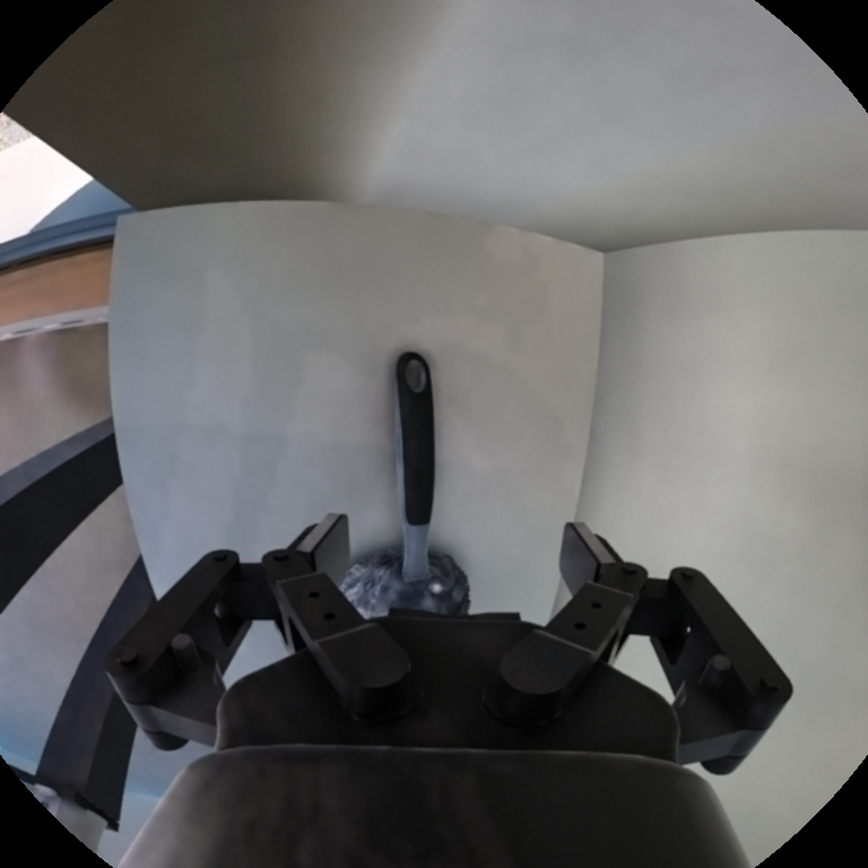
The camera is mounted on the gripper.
1. aim check on the spot at <347, 415>, tolerance 44 mm
Yes or no?
no
2. Distance of the grey duster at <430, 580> from the lens?
approximately 267 mm
3. Tell me whether the jaws would still fall short of the spot at <216, 250> once pushed 90 mm along their axis. Yes or no?
no
4. Do I correct left or right to get aligned with the grey duster?
left
5. What is the fingertip distance to the spot at <537, 294>?
approximately 215 mm
6. Which side of the fingers is the spot at <216, 250> on, and how far over?
157 mm left
